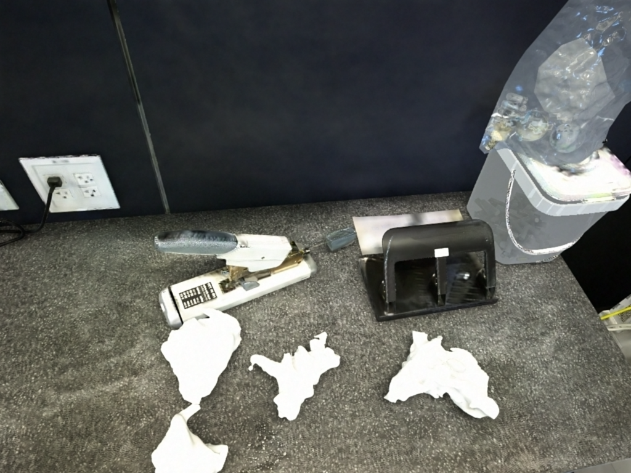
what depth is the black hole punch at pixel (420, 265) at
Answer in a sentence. The z-distance from the camera to the black hole punch at pixel (420, 265) is 935 millimeters.
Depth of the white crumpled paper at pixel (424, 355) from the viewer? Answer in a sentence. The white crumpled paper at pixel (424, 355) has a depth from the camera of 782 millimeters.
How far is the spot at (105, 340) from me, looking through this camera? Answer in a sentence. Measured from the camera, the spot at (105, 340) is 789 millimeters away.
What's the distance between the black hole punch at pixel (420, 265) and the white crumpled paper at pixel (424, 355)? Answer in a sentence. The distance from the black hole punch at pixel (420, 265) to the white crumpled paper at pixel (424, 355) is 218 millimeters.
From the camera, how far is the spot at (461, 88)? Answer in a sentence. Relative to the camera, the spot at (461, 88) sits at a depth of 852 millimeters.
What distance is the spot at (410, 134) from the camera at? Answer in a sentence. The spot at (410, 134) is at a depth of 923 millimeters.
